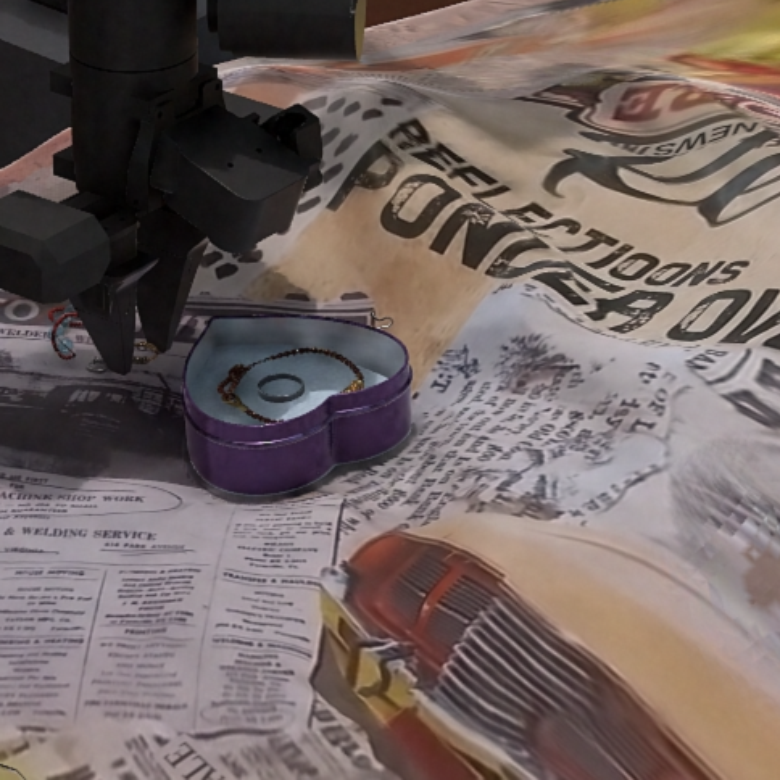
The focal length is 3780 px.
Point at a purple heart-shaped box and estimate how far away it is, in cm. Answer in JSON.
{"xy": [384, 423], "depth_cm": 169.0}
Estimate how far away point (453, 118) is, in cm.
187.4
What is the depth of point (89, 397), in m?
1.730
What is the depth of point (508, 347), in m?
1.720
